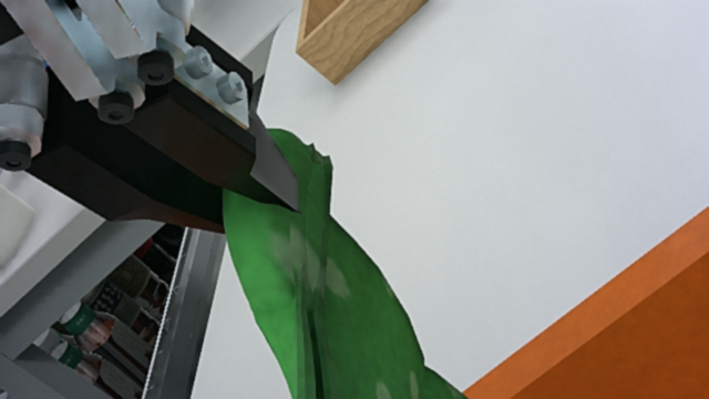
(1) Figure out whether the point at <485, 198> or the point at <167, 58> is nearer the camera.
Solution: point at <167, 58>
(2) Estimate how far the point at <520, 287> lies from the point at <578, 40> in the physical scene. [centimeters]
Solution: 18.0
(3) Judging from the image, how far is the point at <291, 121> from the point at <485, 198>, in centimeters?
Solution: 35.2
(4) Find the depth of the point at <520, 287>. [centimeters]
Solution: 72.2
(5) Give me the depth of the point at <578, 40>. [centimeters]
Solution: 84.1
